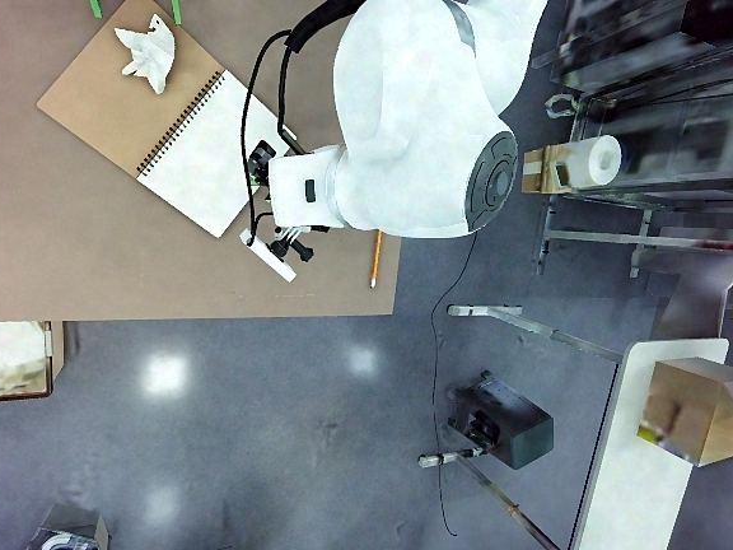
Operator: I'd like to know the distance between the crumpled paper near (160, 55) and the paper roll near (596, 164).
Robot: About 189.7cm.
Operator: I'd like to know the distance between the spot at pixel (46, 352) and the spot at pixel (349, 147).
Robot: About 131.8cm.
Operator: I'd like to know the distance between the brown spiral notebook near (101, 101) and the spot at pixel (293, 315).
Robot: About 42.5cm.
